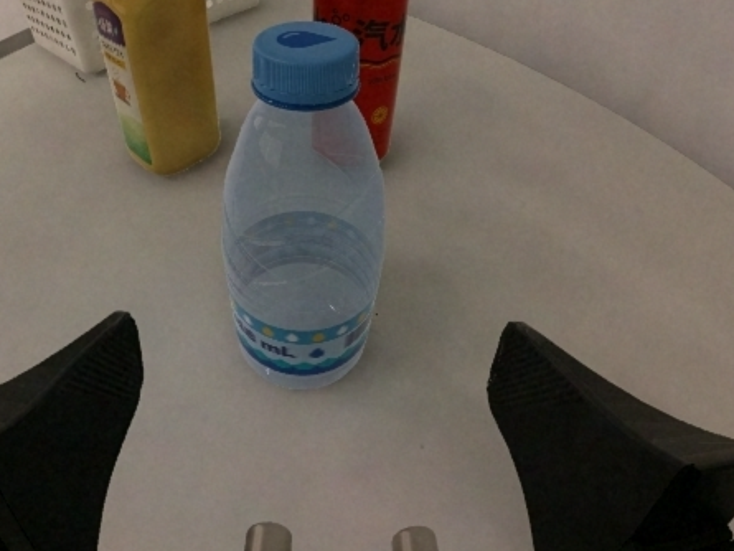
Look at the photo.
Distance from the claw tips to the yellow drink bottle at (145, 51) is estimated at 22.6 cm.
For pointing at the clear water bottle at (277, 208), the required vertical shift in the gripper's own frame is up.
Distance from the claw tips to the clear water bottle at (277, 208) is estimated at 5.3 cm.
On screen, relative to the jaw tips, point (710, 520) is lower.
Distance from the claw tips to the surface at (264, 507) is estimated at 11.7 cm.
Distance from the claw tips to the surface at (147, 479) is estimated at 13.6 cm.
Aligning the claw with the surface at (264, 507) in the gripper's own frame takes 2.0 cm left and 10.9 cm down.
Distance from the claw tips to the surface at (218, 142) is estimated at 26.5 cm.
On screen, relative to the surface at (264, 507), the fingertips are higher.
